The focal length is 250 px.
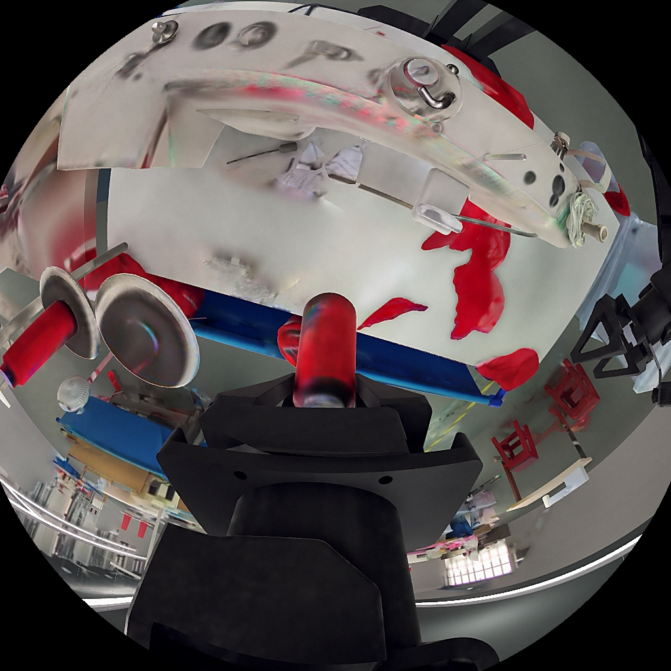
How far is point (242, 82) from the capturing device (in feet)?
0.335

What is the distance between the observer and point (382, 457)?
0.207 feet

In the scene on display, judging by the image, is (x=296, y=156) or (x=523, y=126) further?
(x=296, y=156)

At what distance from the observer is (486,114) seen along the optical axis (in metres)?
0.109

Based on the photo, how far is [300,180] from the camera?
0.320 meters

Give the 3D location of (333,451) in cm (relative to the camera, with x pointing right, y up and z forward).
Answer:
(0.0, -3.3, 6.6)

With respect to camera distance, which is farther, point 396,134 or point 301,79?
point 396,134

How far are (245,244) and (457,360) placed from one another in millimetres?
496

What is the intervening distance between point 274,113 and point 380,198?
21.7 cm

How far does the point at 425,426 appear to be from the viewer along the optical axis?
89 mm

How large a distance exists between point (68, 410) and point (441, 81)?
1599 mm

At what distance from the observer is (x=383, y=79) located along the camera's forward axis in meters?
0.102

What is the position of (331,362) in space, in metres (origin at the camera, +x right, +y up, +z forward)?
(-0.002, -0.015, 0.145)

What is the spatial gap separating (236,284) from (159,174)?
0.818 feet

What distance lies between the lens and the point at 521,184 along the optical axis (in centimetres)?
13.8

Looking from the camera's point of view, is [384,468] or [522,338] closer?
[384,468]

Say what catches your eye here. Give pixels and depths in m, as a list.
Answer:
- small grey fan (75, 385): 0.750 m
- red thread cone (323, 342): 0.158 m
- white scrap (344, 169): 0.311 m
- red scrap (517, 362): 0.534 m
- white sewing machine (184, 95): 0.106 m

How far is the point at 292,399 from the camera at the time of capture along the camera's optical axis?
150 millimetres
